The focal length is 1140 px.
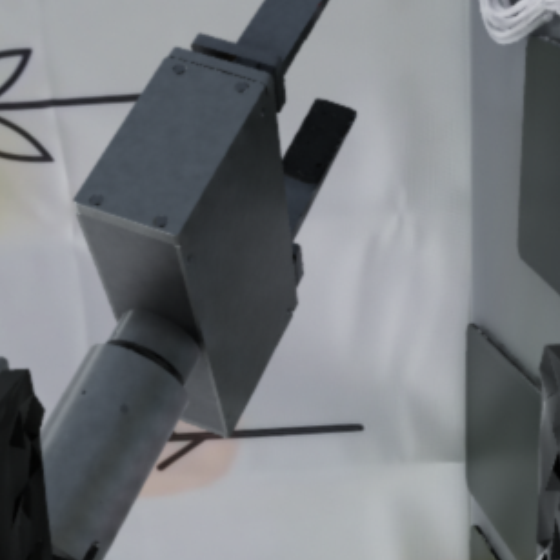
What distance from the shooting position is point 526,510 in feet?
2.399

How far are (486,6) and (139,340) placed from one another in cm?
35.5

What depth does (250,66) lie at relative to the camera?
17.91 inches

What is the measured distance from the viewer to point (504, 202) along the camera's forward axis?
2.480ft

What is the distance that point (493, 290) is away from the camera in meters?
0.792

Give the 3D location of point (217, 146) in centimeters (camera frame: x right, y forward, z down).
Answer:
(-2.3, 43.2, -4.9)

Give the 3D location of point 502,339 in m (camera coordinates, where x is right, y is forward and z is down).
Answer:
(0.152, 0.779, 0.040)

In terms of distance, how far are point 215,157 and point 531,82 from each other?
0.302 m

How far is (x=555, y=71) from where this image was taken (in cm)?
63.2

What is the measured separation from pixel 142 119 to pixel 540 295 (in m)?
0.338

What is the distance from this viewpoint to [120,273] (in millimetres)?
452

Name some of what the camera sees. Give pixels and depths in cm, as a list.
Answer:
- white coiled cable (544,2): 62.3 cm

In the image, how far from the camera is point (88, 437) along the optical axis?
43.5cm

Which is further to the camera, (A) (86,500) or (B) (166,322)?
(B) (166,322)

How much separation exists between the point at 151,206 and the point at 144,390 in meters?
0.076

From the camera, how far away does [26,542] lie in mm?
84
